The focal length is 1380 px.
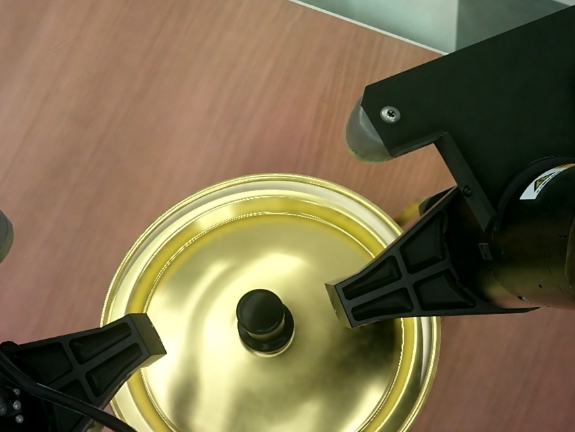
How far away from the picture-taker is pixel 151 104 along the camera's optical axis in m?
0.83

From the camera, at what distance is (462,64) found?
21.84 inches

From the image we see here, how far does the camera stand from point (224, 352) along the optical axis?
2.223 ft

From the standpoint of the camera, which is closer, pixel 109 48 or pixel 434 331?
pixel 434 331

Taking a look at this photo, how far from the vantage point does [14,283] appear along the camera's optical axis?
80.5cm

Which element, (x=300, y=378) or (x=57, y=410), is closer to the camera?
(x=57, y=410)

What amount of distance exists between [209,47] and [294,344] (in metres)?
0.24

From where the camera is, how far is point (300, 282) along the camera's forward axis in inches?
27.06

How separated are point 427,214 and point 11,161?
0.33 m

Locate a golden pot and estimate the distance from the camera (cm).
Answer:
(314, 190), 70.7 cm

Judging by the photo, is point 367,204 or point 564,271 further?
point 367,204

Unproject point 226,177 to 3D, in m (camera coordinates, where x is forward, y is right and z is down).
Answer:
(0.814, -0.036, -0.022)

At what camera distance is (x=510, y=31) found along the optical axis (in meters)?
0.56

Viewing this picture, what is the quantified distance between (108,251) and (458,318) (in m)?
0.20

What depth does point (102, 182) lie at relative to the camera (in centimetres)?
82.0

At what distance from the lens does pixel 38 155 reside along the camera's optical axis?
0.83m

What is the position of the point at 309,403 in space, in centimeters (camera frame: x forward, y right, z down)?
(66.6, 1.1, 9.0)

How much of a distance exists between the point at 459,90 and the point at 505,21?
0.24 metres
